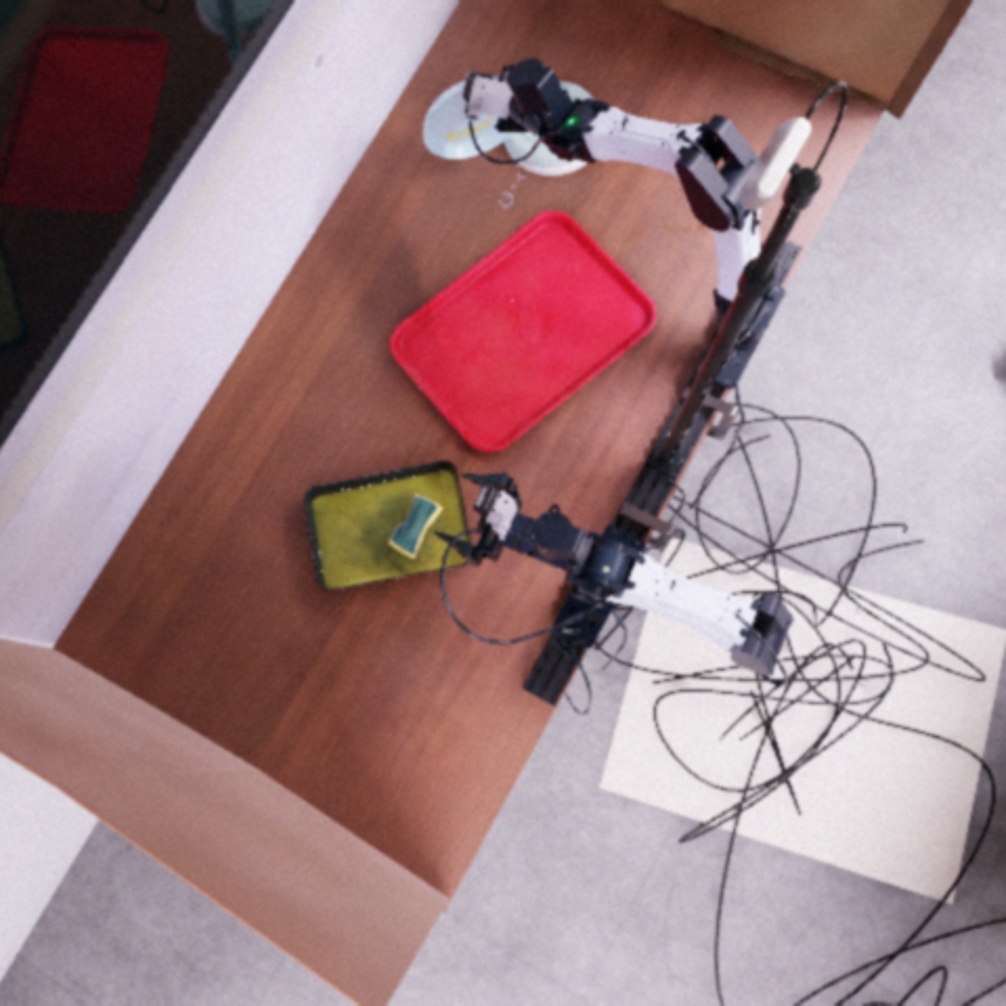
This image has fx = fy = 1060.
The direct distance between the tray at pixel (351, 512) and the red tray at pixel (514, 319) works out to 0.45 metres.
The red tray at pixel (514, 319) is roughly 0.41 metres across.
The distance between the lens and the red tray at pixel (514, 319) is 1.89 metres.
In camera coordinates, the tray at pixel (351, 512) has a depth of 1.84 metres.
